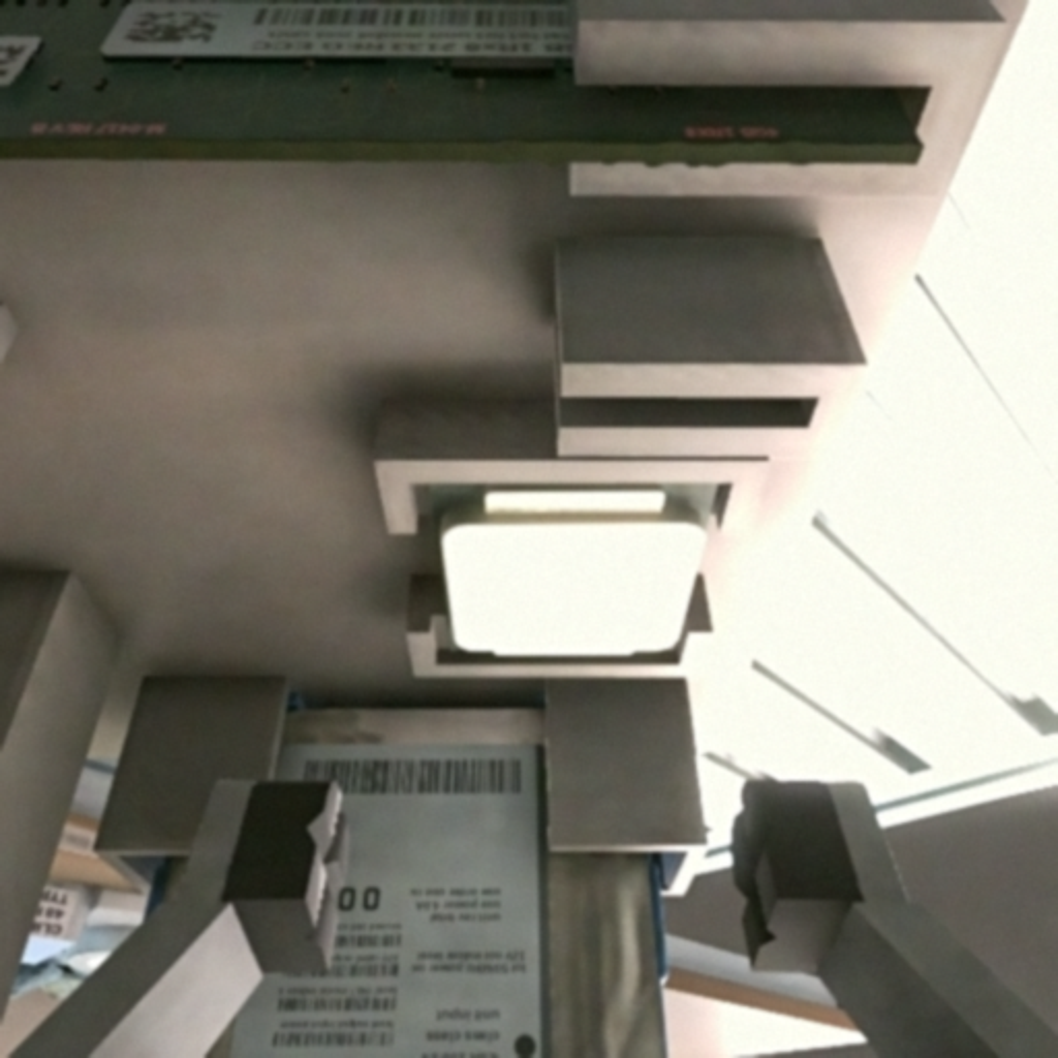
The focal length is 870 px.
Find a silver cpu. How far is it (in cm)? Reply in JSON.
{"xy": [536, 583], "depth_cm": 14.8}
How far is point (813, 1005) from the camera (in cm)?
109.8
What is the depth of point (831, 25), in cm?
7.1
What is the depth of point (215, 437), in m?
0.142
